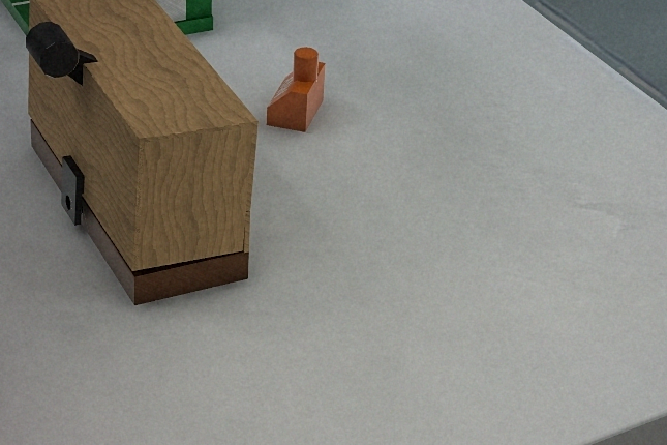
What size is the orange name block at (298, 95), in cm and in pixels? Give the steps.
Real size ≈ 4.7 cm
Opposite edges: (283, 128), (318, 56)
Size in pixels = √((318 − 283)² + (128 − 56)²) = 80 px
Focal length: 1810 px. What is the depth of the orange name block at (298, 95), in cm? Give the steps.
Depth = focal length × real size ÷ size in pixels = 1810 × 4.7 ÷ 80 = 106.3 cm
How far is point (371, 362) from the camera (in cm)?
88.0
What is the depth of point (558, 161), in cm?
105.1
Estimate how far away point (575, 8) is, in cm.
277.1
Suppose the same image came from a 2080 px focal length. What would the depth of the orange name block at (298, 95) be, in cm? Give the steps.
Depth = focal length × real size ÷ size in pixels = 2080 × 4.7 ÷ 80 = 122.2 cm
